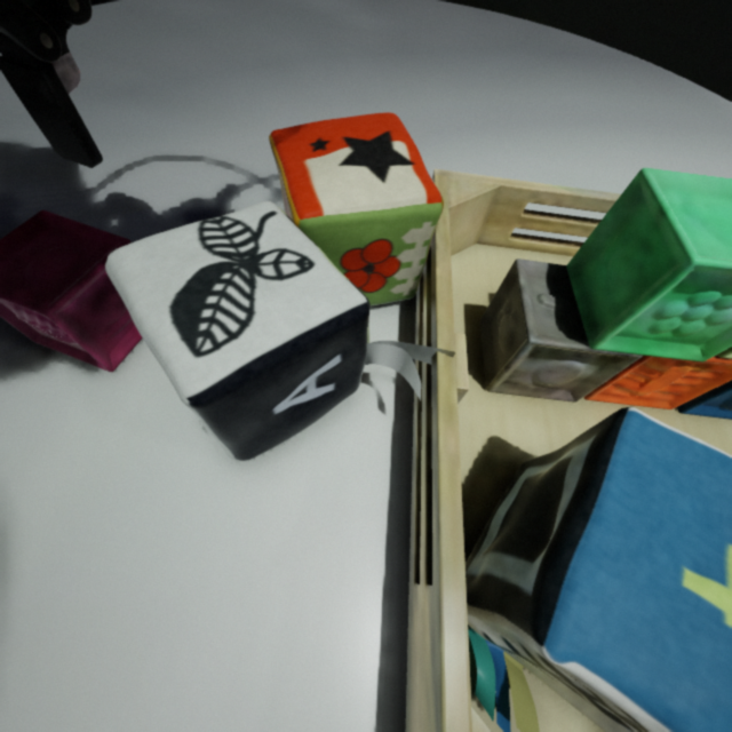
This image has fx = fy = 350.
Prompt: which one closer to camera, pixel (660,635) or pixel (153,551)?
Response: Pixel (660,635).

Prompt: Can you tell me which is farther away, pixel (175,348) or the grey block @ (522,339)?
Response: The grey block @ (522,339).

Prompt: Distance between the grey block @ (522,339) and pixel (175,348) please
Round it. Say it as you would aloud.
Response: Fifteen centimetres.

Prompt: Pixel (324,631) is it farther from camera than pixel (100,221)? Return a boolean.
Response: False

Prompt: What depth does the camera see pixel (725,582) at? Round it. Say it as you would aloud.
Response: Nine centimetres.

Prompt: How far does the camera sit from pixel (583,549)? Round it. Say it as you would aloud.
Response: Nine centimetres.

